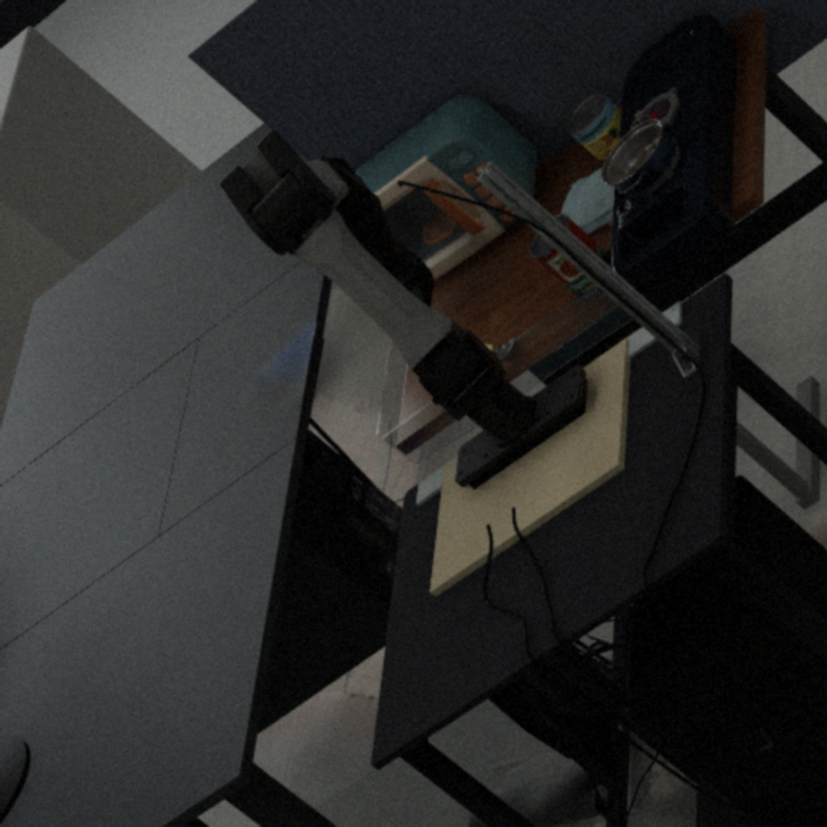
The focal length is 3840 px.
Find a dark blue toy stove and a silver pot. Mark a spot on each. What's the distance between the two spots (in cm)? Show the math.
Dark blue toy stove: at (676, 73), depth ≈ 477.6 cm
Silver pot: at (643, 168), depth ≈ 460.5 cm
Offset in the image plane ≈ 13.6 cm
Depth offset = 477.6 − 460.5 = 17.1 cm
Straight-line distance = √(offset in the image plane² + depth offset²) = √(13.6² + 17.1²) = 21.8 cm
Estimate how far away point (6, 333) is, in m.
6.688
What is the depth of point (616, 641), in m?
5.499
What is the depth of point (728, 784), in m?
4.395
